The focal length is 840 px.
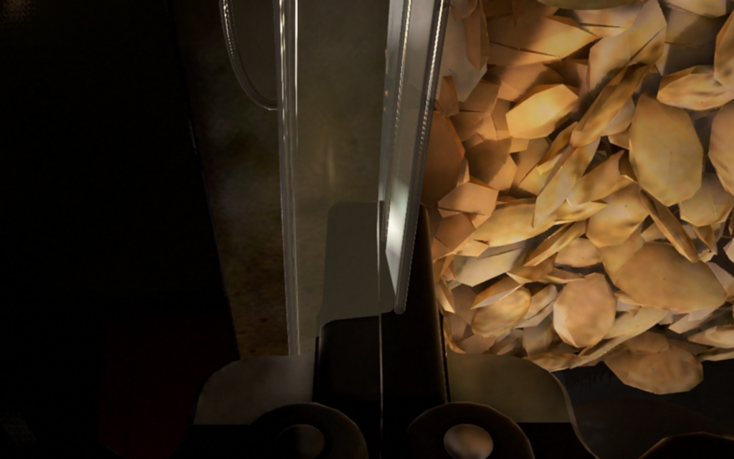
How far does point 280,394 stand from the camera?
86 mm

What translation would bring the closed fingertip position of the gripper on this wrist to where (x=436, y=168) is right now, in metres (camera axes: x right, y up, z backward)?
(0.008, 0.013, -0.003)

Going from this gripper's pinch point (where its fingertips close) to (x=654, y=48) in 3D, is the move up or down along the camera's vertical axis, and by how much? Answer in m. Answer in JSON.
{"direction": "up", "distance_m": 0.028}

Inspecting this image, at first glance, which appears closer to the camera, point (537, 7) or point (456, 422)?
point (456, 422)

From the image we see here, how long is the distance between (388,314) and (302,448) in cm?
2.2

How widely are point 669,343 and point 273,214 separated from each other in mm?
93

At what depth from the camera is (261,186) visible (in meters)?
0.186

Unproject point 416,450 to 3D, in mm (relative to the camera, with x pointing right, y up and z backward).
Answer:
(4, -19, -73)

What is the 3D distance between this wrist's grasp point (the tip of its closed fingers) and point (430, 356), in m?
0.034

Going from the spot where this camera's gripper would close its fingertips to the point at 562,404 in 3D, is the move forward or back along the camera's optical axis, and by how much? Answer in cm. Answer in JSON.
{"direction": "back", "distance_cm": 3.4}

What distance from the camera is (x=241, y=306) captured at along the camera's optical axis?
0.222 m

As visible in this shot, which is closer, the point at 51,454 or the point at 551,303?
the point at 51,454

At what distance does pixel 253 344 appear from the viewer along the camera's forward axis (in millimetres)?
237

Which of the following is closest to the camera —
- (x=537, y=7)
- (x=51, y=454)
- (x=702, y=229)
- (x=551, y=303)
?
(x=51, y=454)

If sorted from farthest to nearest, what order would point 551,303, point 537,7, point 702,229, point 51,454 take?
point 551,303, point 702,229, point 537,7, point 51,454

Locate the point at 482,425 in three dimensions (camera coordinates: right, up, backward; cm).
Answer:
(1.0, -1.8, -7.5)

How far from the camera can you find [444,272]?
14.3 centimetres

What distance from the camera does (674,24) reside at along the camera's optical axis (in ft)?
0.363

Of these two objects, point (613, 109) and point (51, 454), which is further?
point (613, 109)

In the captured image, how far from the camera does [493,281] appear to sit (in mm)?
170

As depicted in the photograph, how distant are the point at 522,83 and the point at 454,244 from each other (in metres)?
0.029

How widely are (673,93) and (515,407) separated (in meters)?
0.053

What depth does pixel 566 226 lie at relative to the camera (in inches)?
5.82

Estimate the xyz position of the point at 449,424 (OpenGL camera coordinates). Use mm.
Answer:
(7, -17, -75)

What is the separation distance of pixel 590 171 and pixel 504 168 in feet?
0.044

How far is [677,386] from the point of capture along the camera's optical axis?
18.5 cm
